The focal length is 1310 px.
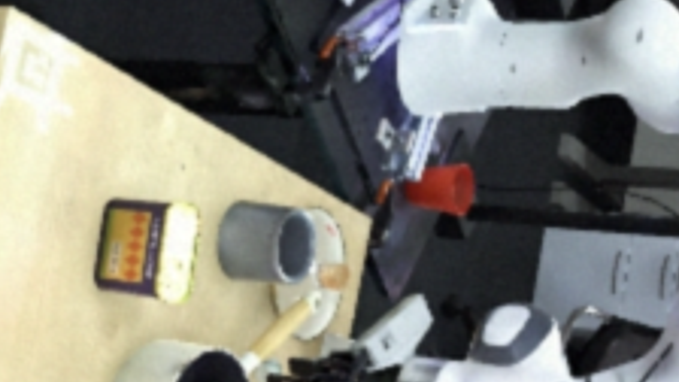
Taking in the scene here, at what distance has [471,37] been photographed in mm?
1739

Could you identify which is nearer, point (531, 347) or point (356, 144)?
point (531, 347)

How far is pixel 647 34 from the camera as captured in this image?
5.091ft

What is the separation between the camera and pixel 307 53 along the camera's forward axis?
1683 mm

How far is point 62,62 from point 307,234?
0.392 m

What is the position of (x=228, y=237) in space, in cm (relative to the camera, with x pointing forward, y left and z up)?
(148.0, 12.5, -5.3)

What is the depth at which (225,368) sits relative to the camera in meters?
1.421

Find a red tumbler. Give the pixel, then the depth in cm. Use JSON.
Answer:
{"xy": [447, 198], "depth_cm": 190.3}

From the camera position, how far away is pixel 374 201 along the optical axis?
1850 mm

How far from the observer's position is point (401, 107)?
6.169ft

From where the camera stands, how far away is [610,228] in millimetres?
1984

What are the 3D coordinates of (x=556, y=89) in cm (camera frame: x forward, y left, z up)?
(168.6, -27.5, 12.9)

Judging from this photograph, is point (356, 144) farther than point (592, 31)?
Yes

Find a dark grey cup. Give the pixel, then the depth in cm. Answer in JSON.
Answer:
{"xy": [259, 237], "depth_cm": 146.3}

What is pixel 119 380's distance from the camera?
1.331 m

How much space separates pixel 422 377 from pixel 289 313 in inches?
6.61

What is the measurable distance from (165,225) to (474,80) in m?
0.608

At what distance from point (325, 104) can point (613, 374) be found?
514 mm

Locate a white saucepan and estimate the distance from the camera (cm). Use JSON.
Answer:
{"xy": [171, 371], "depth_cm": 131.4}
